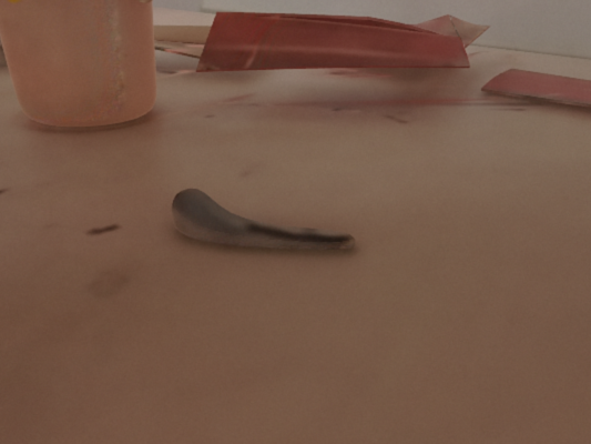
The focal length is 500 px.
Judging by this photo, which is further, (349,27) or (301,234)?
(349,27)

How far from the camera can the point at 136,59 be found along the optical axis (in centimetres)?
44.5

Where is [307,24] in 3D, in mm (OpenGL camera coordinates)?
(12, 201, -512)

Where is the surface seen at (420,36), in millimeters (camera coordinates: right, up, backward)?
(132, 196, -534)

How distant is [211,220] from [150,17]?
0.280 metres

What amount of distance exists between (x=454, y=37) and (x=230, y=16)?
240 mm

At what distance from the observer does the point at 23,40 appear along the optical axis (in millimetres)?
405

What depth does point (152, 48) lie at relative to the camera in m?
0.469

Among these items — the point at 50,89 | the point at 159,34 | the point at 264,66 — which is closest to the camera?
the point at 50,89

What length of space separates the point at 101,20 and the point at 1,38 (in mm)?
95

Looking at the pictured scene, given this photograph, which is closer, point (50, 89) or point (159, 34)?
point (50, 89)

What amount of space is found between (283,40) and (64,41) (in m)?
0.203

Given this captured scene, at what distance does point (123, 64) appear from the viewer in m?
0.435

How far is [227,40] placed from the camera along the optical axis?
0.494 m

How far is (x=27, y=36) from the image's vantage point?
0.402 meters

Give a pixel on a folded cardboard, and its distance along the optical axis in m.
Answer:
(323, 33), 0.508 m

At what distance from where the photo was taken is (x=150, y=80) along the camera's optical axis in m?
0.471

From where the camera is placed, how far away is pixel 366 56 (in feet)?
1.669
